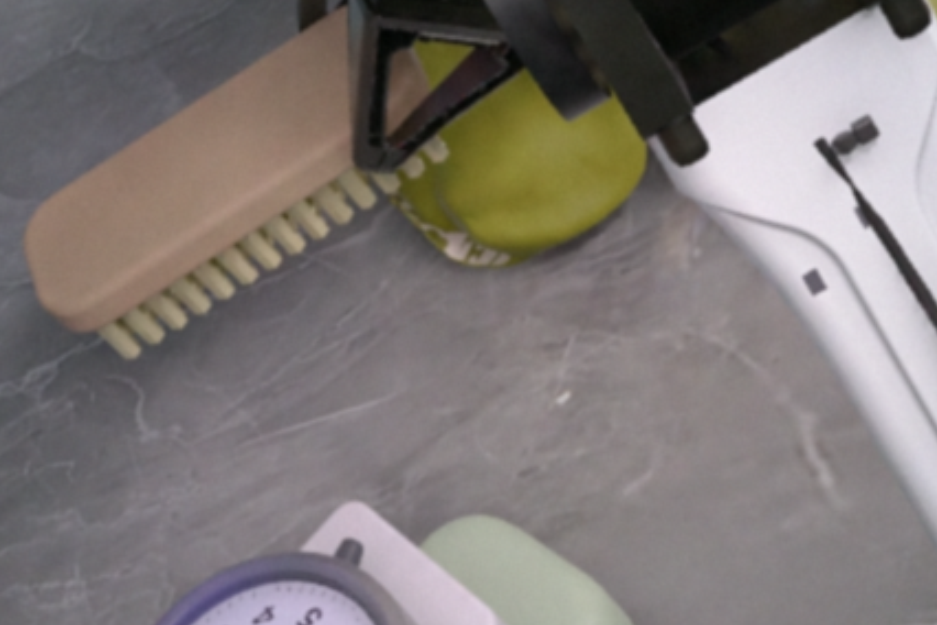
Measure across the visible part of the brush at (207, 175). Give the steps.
Actual span ≈ 6.0 cm
Endpoints: (170, 119), (268, 268)
Apparent span = sqrt((268 - 170)^2 + (268 - 119)^2) = 178 px
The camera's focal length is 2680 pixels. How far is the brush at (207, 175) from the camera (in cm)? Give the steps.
Distance = focal length * actual span / apparent span = 2680 * 6.0 / 178 = 90.3 cm
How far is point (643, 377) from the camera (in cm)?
93.0
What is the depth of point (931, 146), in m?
0.54
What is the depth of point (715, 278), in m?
0.94
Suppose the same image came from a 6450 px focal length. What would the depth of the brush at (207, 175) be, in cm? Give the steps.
Distance = focal length * actual span / apparent span = 6450 * 6.0 / 178 = 217.4 cm
